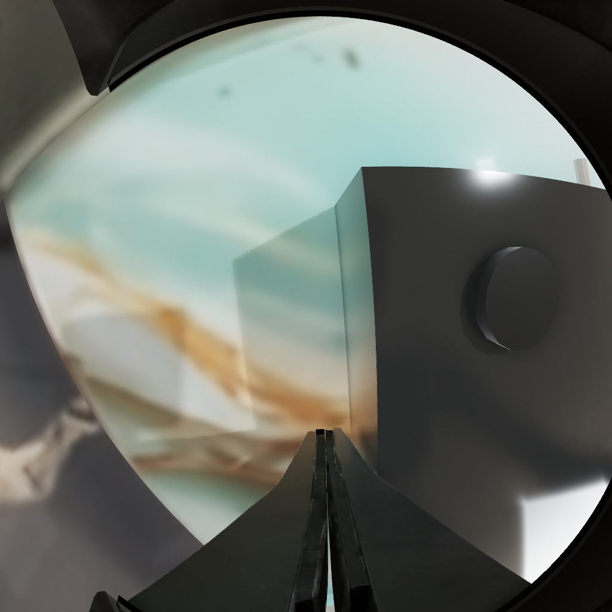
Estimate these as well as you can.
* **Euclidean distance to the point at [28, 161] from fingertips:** 16.2 cm.
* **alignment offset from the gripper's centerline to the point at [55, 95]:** Left 9.4 cm, up 12.1 cm.
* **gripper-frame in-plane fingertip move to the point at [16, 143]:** Left 11.7 cm, up 10.8 cm.
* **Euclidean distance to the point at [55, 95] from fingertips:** 15.3 cm.
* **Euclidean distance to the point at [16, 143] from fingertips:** 16.0 cm.
